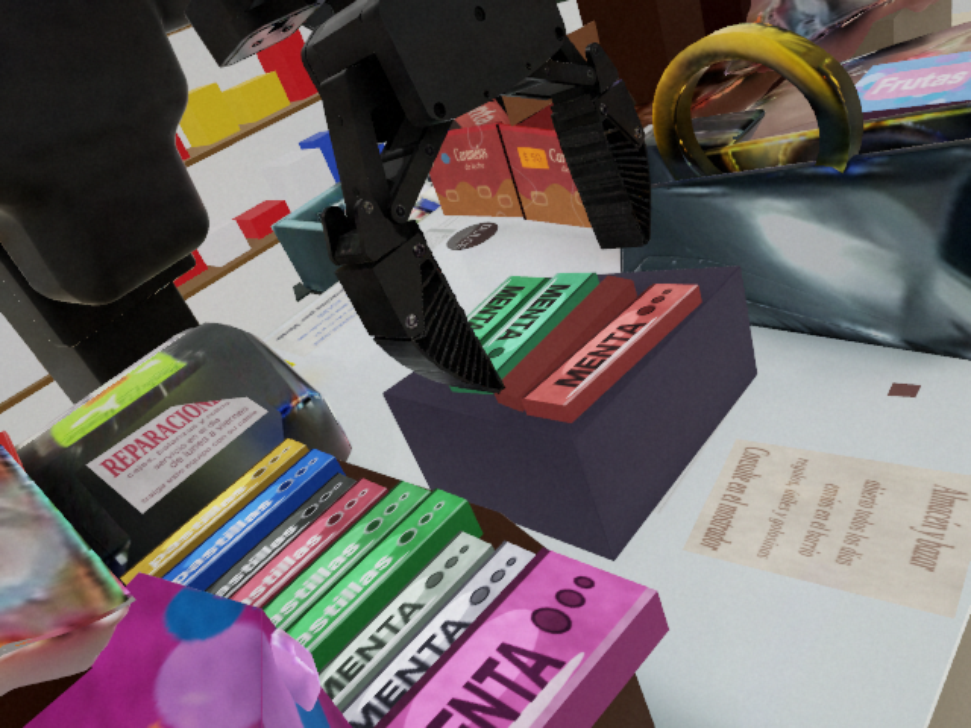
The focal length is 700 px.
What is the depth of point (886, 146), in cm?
34.0
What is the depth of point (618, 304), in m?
0.327
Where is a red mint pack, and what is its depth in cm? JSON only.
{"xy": [601, 360], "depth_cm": 28.9}
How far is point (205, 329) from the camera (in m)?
0.349
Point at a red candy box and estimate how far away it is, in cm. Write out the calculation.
Position in the image: (483, 184)
Opposite edges: (461, 129), (481, 216)
Apparent size = sqrt((481 - 461)^2 + (216 - 129)^2) = 89 px
True size ≈ 7.9 cm
Depth = focal length * true size / apparent size = 700 * 7.9 / 89 = 62.1 cm
